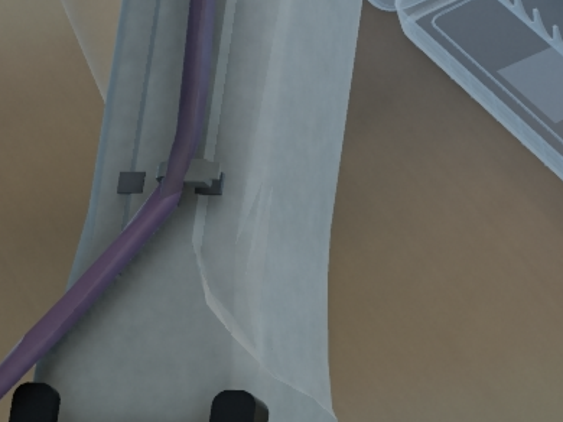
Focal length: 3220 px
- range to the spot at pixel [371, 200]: 109.1 cm
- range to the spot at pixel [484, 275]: 104.2 cm
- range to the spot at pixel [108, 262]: 74.1 cm
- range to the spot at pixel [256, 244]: 74.3 cm
